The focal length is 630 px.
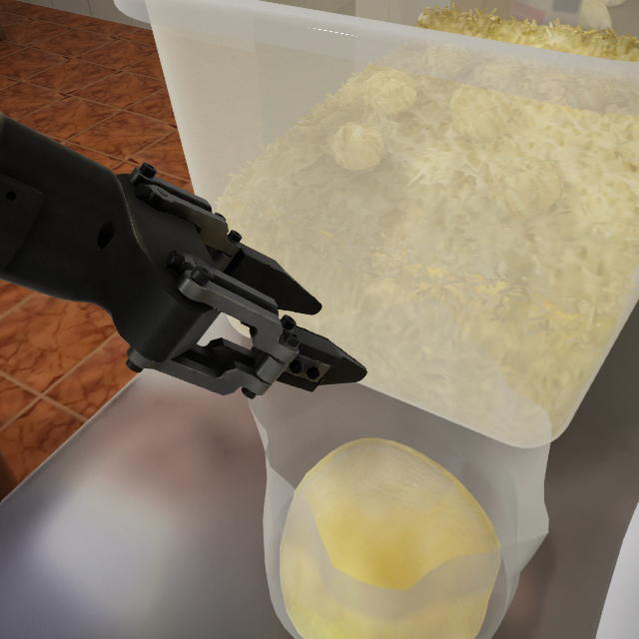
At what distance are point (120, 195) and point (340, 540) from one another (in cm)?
19.6

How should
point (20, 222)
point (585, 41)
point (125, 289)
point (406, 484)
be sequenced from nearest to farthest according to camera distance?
point (20, 222) → point (125, 289) → point (406, 484) → point (585, 41)

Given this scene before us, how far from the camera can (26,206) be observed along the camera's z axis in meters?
0.18

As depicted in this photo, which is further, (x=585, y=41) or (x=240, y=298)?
(x=585, y=41)

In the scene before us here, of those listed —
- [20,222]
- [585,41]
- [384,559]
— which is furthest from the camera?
[585,41]

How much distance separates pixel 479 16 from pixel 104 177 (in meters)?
0.56

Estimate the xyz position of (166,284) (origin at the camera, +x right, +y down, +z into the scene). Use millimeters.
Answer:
(-50, -12, 206)

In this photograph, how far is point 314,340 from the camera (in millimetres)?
260

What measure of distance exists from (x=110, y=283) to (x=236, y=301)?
0.136 ft

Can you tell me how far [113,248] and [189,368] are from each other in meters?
0.05

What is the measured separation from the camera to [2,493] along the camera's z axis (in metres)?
1.19

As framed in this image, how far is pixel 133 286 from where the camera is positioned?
0.676 ft

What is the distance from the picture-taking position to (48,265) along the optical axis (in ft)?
0.65

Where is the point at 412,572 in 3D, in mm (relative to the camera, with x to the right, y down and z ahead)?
(44, 120, 301)

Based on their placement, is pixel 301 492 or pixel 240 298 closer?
pixel 240 298

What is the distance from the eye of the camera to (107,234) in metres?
0.21

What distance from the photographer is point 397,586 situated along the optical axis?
0.30m

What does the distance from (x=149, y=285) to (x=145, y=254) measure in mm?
14

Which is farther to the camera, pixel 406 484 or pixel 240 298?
pixel 406 484

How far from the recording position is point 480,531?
12.96 inches

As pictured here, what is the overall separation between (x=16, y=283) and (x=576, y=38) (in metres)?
0.59

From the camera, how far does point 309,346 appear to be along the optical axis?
0.25 m

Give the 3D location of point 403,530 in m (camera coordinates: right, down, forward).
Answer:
(0.042, 0.104, 0.312)
